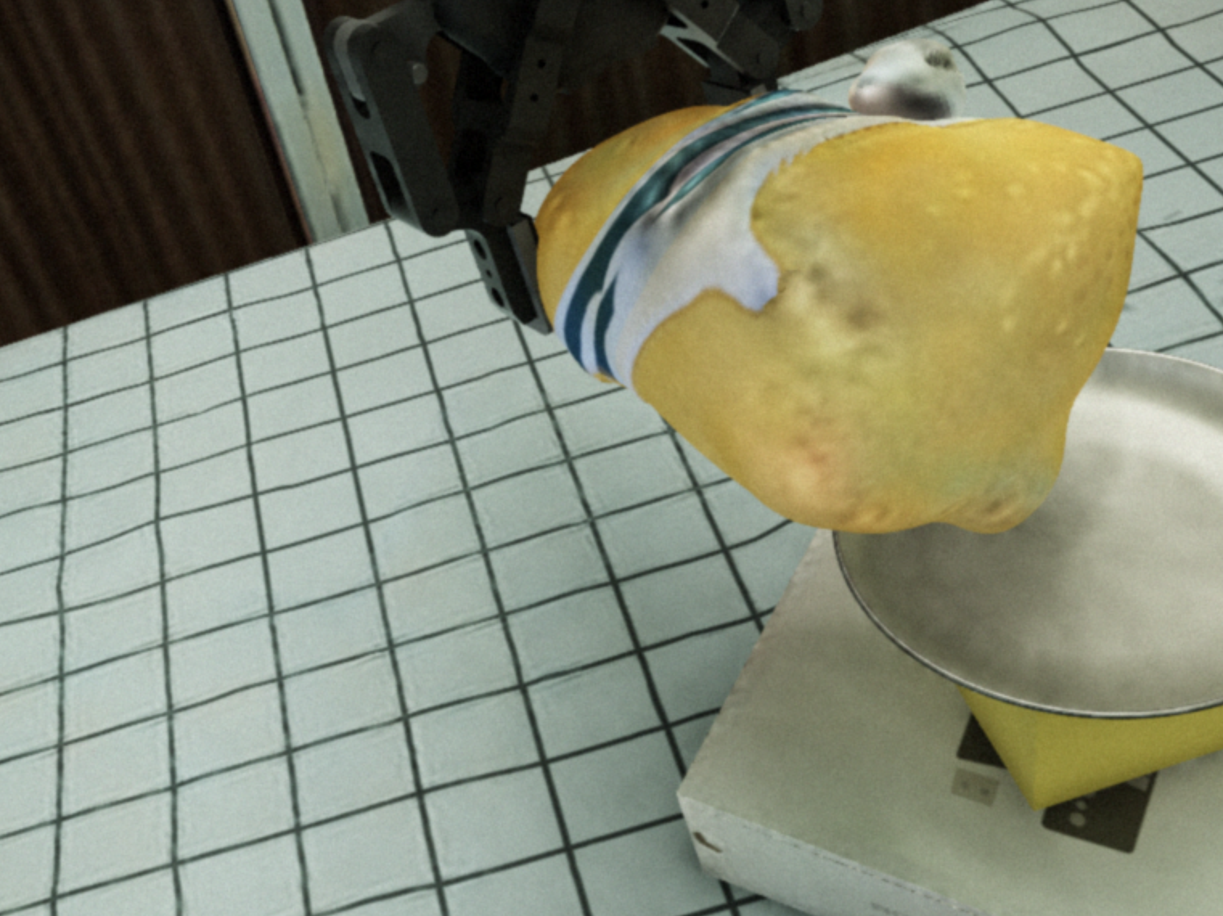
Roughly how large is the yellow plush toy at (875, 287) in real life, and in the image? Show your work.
Actual span ≈ 13.9 cm
Edges: (611, 136), (1074, 401)
Span in pixels = sqrt((1074 - 611)^2 + (401 - 136)^2) = 533 px
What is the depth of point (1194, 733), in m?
0.443
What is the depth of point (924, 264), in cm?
32.9
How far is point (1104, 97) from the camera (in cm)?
77.6
